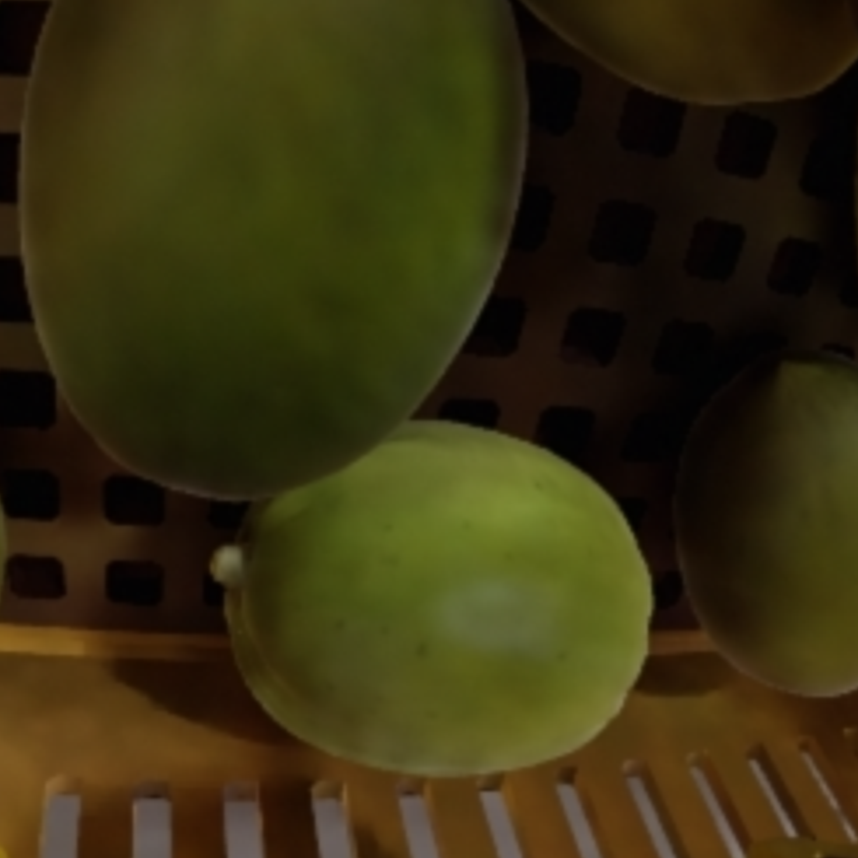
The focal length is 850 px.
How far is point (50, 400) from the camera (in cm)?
14.1
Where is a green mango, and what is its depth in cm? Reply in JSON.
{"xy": [432, 660], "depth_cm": 10.4}
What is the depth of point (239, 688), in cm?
16.1
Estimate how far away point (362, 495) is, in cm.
11.2
